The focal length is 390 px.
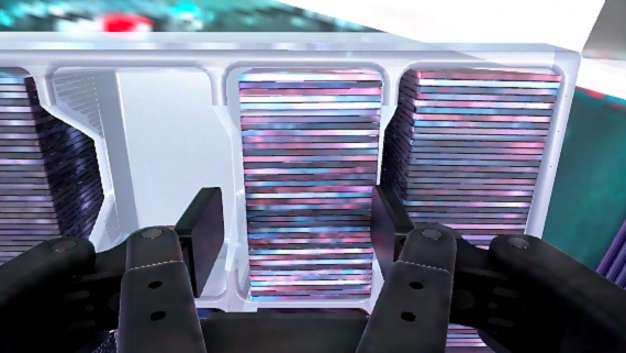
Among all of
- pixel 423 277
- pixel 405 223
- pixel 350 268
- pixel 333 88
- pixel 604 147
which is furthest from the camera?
pixel 604 147

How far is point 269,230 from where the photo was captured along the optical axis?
14.6 cm

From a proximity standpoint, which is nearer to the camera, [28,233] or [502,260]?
[502,260]

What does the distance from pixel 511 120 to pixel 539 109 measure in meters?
0.010

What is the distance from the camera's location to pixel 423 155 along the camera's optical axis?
0.139m

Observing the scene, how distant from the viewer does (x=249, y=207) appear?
143 mm

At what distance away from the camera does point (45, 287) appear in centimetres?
8.0

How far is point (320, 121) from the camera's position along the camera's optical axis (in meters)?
0.133

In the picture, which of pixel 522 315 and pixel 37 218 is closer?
pixel 522 315

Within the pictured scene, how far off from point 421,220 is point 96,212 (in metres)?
0.140

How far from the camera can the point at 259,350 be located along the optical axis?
0.062 meters

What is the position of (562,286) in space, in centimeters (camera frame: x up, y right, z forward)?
(-2.1, 4.8, 7.5)

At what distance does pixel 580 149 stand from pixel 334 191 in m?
0.131

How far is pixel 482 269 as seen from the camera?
8.9 cm

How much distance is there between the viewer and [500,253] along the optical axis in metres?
0.088

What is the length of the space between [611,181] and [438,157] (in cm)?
11.7

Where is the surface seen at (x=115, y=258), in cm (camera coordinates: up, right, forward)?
(-2.0, -4.9, 9.4)

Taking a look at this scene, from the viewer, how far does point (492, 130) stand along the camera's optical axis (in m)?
0.136

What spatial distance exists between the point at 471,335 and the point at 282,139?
0.118 meters

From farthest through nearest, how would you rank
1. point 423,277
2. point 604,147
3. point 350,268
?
point 604,147 → point 350,268 → point 423,277

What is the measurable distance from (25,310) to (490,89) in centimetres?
14.5

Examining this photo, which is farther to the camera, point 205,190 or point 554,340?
point 205,190

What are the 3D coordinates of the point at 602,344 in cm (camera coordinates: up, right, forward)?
(-2.9, 5.0, 6.7)
